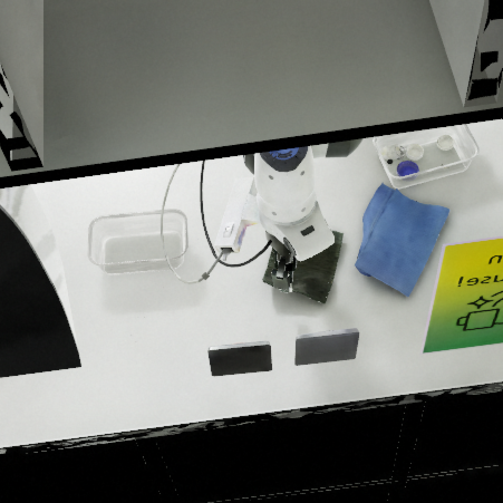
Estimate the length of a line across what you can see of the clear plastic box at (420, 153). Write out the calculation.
Actual span ≈ 17.4 cm
Opposite edges: (382, 164), (474, 139)
Span in pixels = √((474 - 382)² + (164 - 139)²) = 95 px
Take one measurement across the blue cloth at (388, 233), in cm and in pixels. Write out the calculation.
Actual span ≈ 13.2 cm
Opposite edges: (362, 221), (430, 253)
Span in pixels = √((430 - 362)² + (253 - 221)²) = 75 px
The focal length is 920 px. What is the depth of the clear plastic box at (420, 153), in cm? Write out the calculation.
Depth = focal length × actual span / span in pixels = 920 × 17.4 / 95 = 168.5 cm
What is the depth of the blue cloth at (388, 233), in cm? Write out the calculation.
Depth = focal length × actual span / span in pixels = 920 × 13.2 / 75 = 161.9 cm
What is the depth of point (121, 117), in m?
0.943
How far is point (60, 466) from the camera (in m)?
1.591
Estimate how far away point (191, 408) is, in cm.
150.1
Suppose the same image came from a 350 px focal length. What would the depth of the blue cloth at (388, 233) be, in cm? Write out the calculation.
Depth = focal length × actual span / span in pixels = 350 × 13.2 / 75 = 61.6 cm
